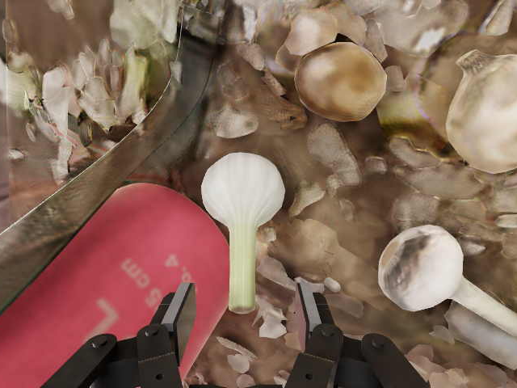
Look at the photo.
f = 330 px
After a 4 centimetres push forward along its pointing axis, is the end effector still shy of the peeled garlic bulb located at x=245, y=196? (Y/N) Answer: Y
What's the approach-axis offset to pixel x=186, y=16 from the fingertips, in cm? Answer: 10
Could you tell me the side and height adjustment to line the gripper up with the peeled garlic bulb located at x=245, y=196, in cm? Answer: left: 0 and up: 4
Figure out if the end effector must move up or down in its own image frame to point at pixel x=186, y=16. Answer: up
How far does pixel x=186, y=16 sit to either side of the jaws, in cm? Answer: left: 4
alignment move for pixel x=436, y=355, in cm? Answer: right: 14 and down: 8
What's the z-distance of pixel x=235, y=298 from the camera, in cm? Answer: 19
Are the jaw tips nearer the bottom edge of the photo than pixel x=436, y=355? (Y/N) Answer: N
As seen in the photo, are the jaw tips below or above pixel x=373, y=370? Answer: above
